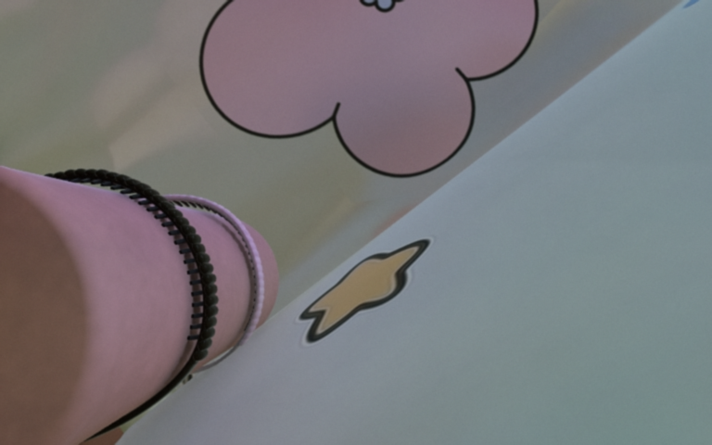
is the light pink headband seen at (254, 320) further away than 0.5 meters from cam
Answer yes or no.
no
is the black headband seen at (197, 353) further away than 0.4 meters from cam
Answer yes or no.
no
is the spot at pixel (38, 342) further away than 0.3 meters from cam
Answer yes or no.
no
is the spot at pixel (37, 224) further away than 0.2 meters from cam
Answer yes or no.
no
